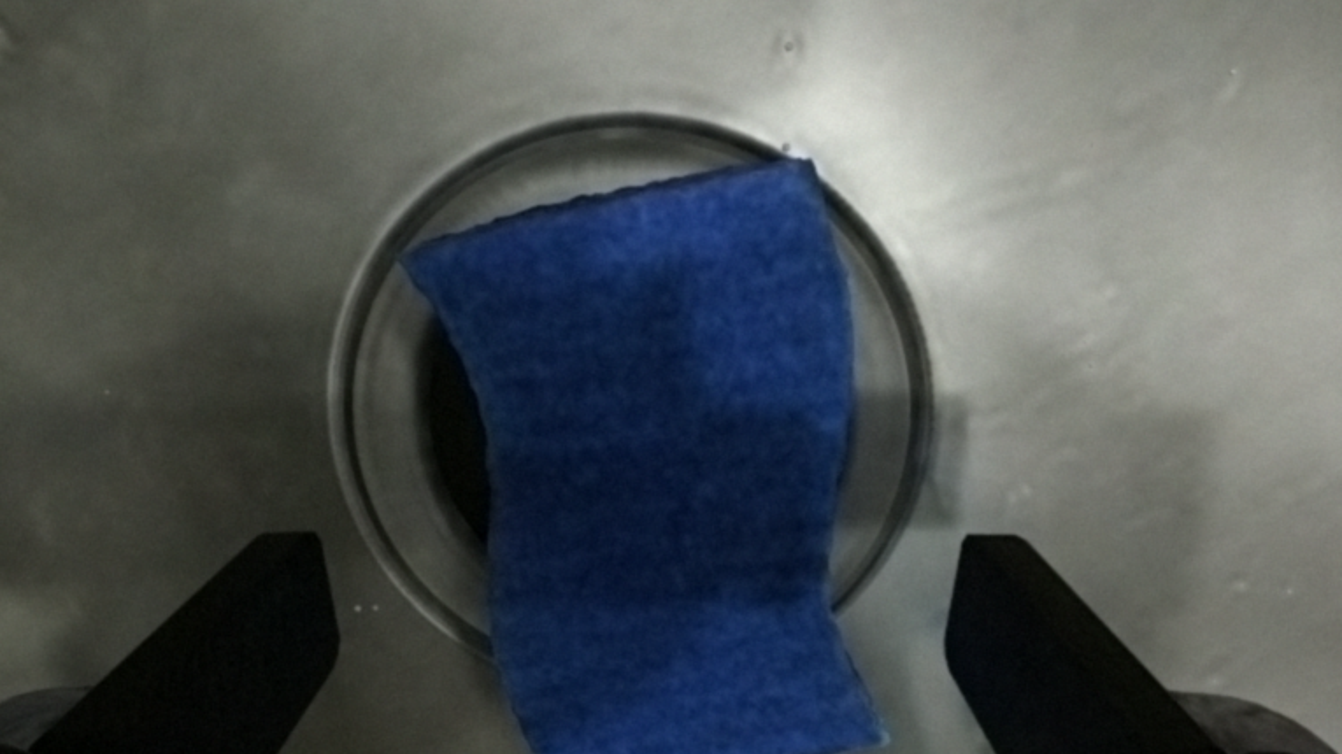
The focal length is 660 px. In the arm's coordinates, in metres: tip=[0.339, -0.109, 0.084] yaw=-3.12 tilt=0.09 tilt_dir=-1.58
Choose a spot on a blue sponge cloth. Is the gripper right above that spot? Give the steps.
Blue sponge cloth: pixel (597, 418)
Going straight down, the gripper lands at: (643, 512)
Offset right in the picture ≈ -0.008 m
Offset up in the picture ≈ 0.017 m
Picture right, in the arm's axes = (cos(yaw), sin(yaw)) = (cos(-3.12), sin(-3.12)) = (-1.000, -0.022)
Picture up, in the arm's axes = (-sin(yaw), cos(yaw)) = (0.022, -1.000)
Move = offset right × picture right + offset up × picture up = -0.008 × (-1.000, -0.022) + 0.017 × (0.022, -1.000) = (0.008, -0.017) m
Target = tip + move = (0.339, -0.109) + (0.008, -0.017) = (0.347, -0.126) m
Length of the move = √(0.008² + (-0.017)²) = 0.019 m
Lined up (within 0.02 m)? 0.019 < 0.02, so yes
